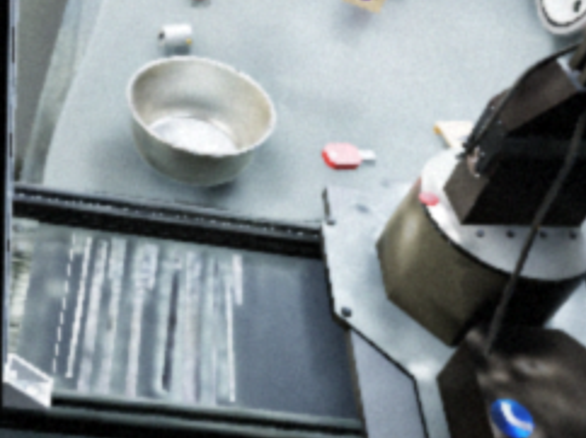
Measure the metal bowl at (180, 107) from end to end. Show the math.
Physical size: about 11.2 cm
Endpoints: (128, 87), (256, 151)
Size in the image = sqrt((256 - 128)^2 + (151 - 87)^2) = 143 px
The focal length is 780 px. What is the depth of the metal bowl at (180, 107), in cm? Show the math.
Distance from the camera = focal length * physical size / size in the image = 780 * 11.2 / 143 = 61.1 cm
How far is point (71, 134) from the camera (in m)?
0.630
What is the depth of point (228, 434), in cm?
46.0
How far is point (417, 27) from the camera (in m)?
0.849
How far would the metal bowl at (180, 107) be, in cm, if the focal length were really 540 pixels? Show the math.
Distance from the camera = focal length * physical size / size in the image = 540 * 11.2 / 143 = 42.3 cm
